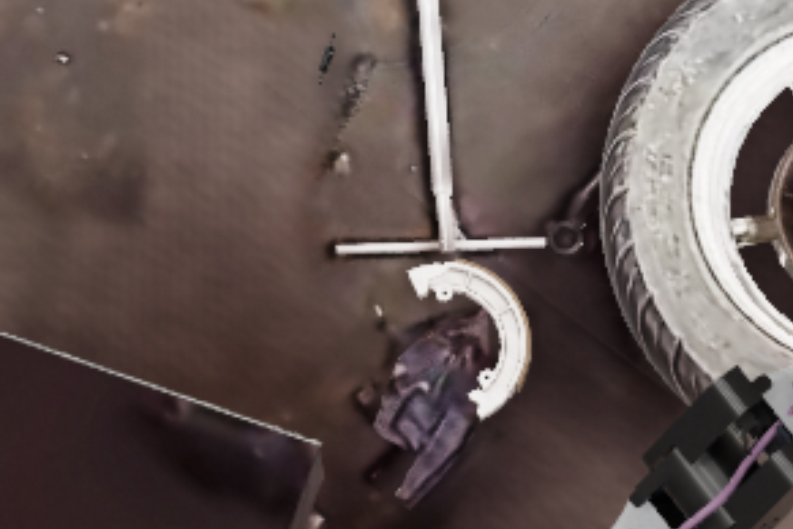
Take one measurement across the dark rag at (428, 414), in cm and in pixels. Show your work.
Physical span ~ 14.8 cm
Endpoints: (397, 499), (466, 314)
Span in pixels = sqrt((466 - 397)**2 + (499 - 314)**2) = 197 px
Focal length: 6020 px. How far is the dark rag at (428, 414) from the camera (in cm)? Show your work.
Distance from the camera = focal length * physical span / span in pixels = 6020 * 14.8 / 197 = 452.3 cm
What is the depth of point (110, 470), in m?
4.331
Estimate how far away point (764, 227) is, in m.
4.442
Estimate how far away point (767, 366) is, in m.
4.368
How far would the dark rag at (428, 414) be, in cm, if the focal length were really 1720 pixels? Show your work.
Distance from the camera = focal length * physical span / span in pixels = 1720 * 14.8 / 197 = 129.2 cm
